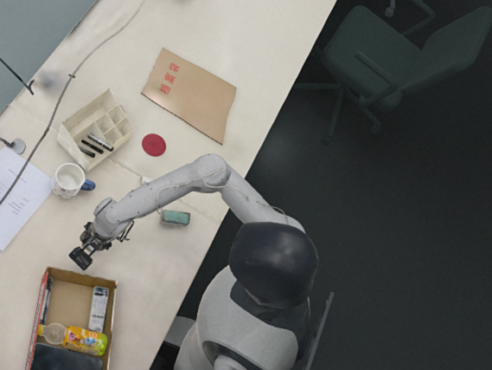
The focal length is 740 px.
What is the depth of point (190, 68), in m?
2.938
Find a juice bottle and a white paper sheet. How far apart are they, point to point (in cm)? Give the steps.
Juice bottle: at (60, 334), depth ≈ 221.0 cm
White paper sheet: at (21, 206), depth ≈ 241.1 cm
Difference across the image ≈ 38.9 cm
Depth difference = 241.1 - 221.0 = 20.1 cm
Total distance = sqrt(difference across the image^2 + depth difference^2) = sqrt(38.9^2 + 20.1^2) = 43.8 cm
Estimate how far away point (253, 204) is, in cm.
214.8
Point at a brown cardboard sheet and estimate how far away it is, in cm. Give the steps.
Location: (190, 94)
Edges: (151, 72), (228, 115)
Size in the image = sqrt((228 - 151)^2 + (115 - 72)^2) = 88 px
True size ≈ 34.1 cm
Depth = focal length * true size / size in the image = 740 * 34.1 / 88 = 286.8 cm
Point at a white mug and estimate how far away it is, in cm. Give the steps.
Location: (67, 182)
Edges: (58, 196), (83, 171)
Size in the image = sqrt((83 - 58)^2 + (196 - 171)^2) = 35 px
True size ≈ 11.2 cm
Depth = focal length * true size / size in the image = 740 * 11.2 / 35 = 236.8 cm
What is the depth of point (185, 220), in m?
2.579
